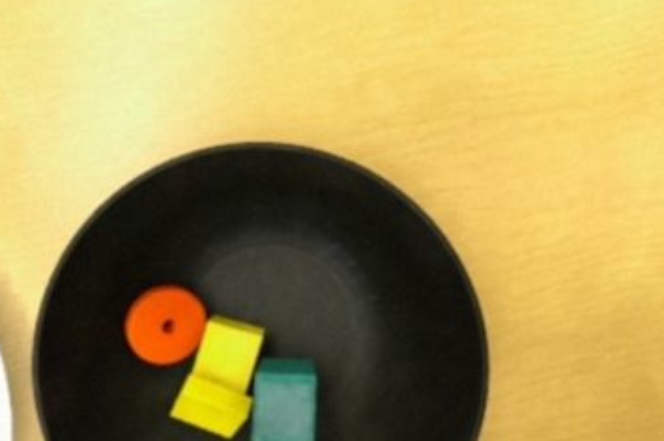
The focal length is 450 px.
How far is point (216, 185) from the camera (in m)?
0.197
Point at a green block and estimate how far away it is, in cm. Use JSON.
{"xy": [294, 402], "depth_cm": 19.0}
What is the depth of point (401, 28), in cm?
23.0
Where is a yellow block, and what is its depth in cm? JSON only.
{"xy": [232, 346], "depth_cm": 21.4}
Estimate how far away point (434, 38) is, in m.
0.230
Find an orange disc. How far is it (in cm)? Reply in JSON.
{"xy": [187, 335], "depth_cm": 21.7}
